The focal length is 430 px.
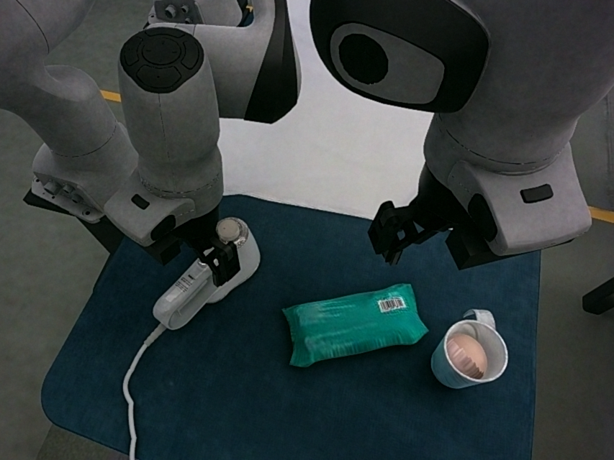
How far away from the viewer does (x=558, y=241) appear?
28.5 cm

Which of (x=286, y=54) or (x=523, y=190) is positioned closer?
(x=523, y=190)

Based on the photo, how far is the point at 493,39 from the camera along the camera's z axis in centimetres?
21.9

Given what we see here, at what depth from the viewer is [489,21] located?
21.4 centimetres

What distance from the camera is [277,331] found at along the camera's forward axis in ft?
2.157

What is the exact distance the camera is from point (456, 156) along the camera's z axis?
293 mm

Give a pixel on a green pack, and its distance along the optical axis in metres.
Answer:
(399, 313), 0.635 metres

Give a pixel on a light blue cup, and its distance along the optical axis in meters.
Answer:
[491, 341], 0.570 meters

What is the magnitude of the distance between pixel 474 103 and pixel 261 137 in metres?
0.629

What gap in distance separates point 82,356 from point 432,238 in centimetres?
59.2

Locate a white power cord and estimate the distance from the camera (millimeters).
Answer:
(131,406), 584 millimeters

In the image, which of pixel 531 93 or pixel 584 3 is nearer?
pixel 584 3

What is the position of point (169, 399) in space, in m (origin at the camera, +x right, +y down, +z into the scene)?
(-0.199, 0.246, 0.609)

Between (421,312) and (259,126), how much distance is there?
47.5cm

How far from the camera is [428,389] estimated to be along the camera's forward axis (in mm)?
617

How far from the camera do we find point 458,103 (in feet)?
0.826

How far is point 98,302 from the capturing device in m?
0.681

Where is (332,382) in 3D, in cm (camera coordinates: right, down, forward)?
(3.7, 22.1, 62.2)

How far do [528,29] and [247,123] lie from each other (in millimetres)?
705

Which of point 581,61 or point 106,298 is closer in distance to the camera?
point 581,61
